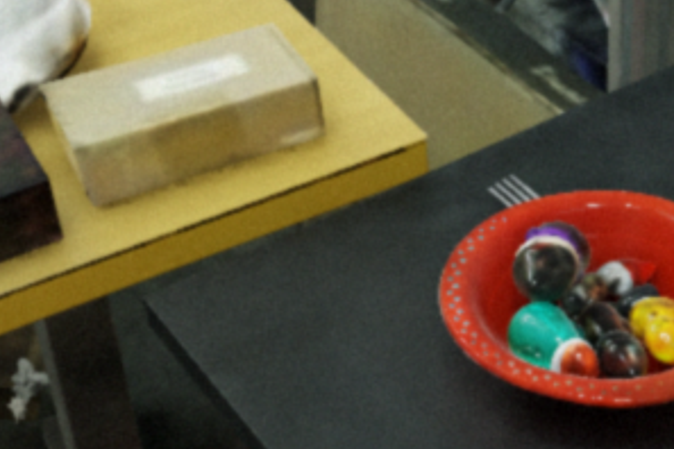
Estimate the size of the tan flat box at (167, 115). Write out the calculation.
Actual size: about 16.1 cm
Edges: (63, 147), (313, 72)
Size in the image = sqrt((313 - 63)^2 + (147 - 72)^2) = 261 px
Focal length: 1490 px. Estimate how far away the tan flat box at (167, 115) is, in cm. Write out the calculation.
Distance = focal length * actual size / size in the image = 1490 * 16.1 / 261 = 91.9 cm
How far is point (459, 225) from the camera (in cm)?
94.9
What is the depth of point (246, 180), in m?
0.95
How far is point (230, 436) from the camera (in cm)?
177.9
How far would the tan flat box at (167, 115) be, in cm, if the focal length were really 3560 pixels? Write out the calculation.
Distance = focal length * actual size / size in the image = 3560 * 16.1 / 261 = 219.6 cm
